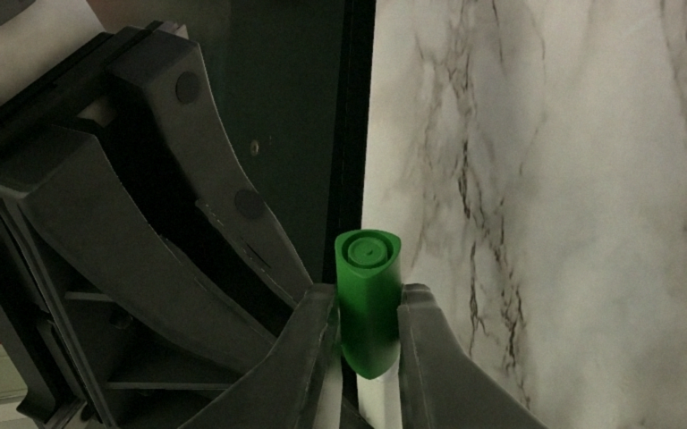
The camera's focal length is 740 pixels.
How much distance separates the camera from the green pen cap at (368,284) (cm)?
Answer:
~12.9 centimetres
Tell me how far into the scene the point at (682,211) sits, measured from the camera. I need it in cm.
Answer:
~21.8 centimetres
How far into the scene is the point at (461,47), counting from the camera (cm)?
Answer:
~29.5 centimetres
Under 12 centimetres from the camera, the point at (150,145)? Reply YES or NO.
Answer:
NO
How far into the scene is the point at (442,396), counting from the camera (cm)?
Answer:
~9.2 centimetres
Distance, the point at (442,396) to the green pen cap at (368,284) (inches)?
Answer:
~1.5 inches
